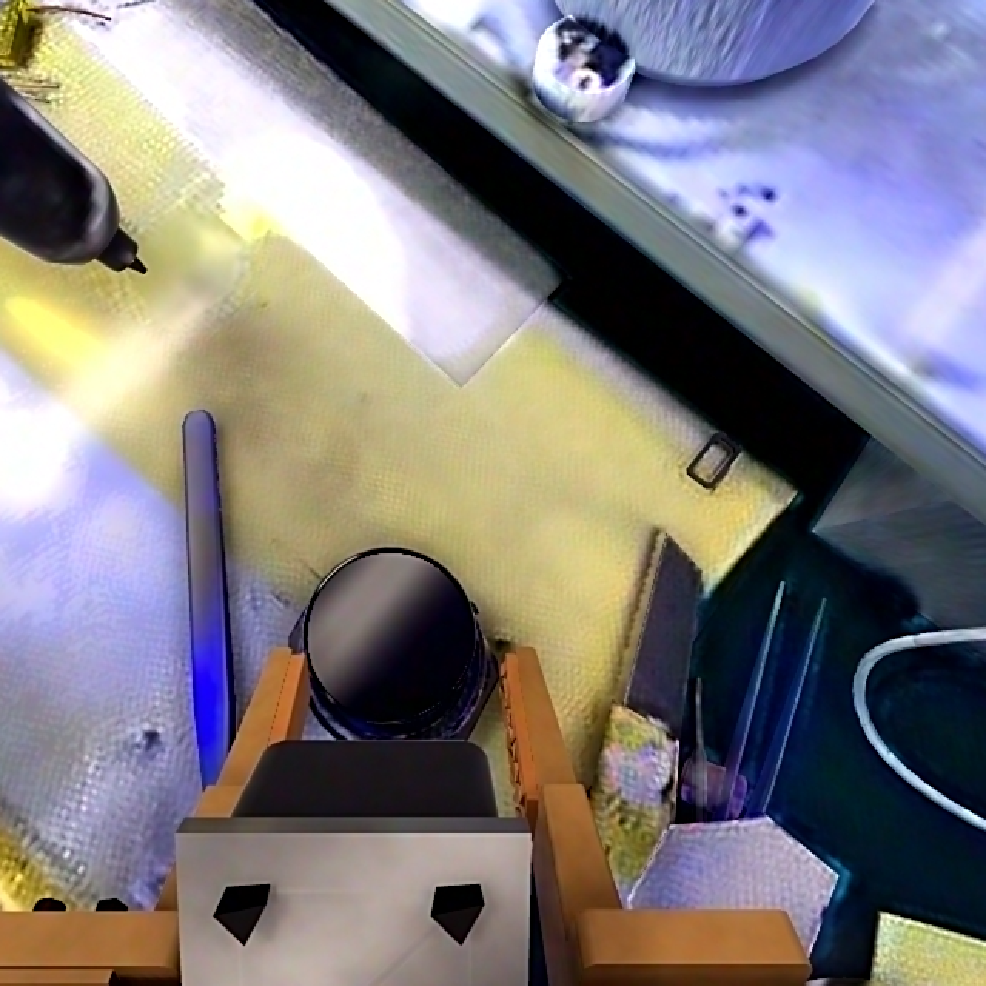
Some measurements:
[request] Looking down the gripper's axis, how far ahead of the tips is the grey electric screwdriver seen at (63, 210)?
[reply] 5.1 centimeters
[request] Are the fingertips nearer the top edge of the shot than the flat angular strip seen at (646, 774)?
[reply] yes
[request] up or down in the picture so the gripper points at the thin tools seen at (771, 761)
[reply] down
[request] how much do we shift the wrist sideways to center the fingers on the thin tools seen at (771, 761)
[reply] 9.7 centimeters to the right
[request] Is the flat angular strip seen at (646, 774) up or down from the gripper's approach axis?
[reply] down
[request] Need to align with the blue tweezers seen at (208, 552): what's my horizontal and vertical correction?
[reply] 5.6 centimeters to the left / 0.1 centimeters up
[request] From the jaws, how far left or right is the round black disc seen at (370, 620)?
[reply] 1.0 centimeters to the left
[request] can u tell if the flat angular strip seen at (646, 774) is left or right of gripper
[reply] right
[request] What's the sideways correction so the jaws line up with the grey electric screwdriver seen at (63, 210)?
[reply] 7.5 centimeters to the left
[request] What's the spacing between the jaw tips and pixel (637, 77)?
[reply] 13.3 centimeters
